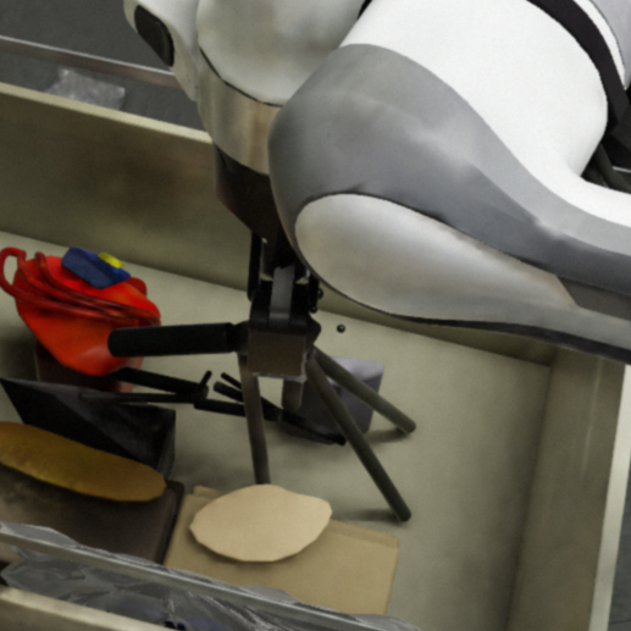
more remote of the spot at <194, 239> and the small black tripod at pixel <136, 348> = the spot at <194, 239>
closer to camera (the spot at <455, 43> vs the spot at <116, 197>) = the spot at <455, 43>
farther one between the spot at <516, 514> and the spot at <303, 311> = the spot at <516, 514>
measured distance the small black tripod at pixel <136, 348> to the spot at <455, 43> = 397 mm
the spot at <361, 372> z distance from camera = 970 mm
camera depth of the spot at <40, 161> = 1022 mm
